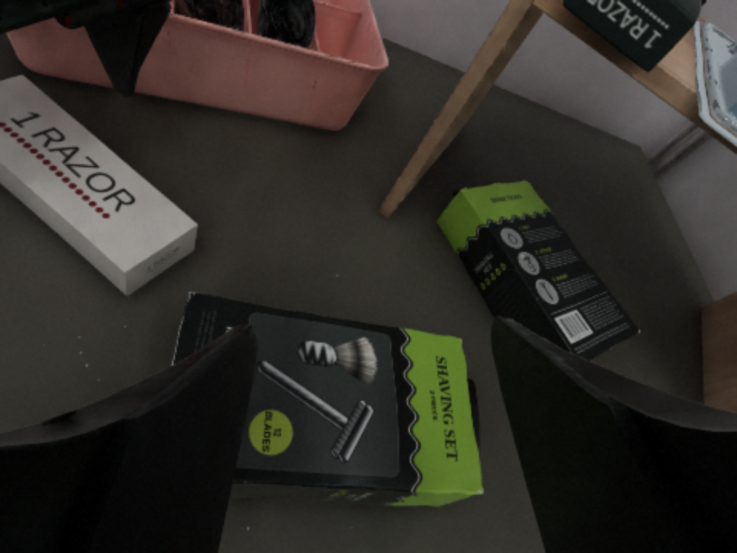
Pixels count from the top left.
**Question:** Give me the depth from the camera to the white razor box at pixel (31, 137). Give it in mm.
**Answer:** Close to 278 mm.

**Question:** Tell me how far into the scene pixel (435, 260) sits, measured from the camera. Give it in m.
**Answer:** Roughly 0.411 m.

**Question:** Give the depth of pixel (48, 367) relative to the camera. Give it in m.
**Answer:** Maybe 0.248 m.

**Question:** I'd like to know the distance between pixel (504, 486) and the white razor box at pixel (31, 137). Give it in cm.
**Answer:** The distance is about 40.2 cm.

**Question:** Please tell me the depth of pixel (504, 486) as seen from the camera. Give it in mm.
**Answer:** The depth is 317 mm.

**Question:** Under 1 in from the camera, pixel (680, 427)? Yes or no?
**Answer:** no

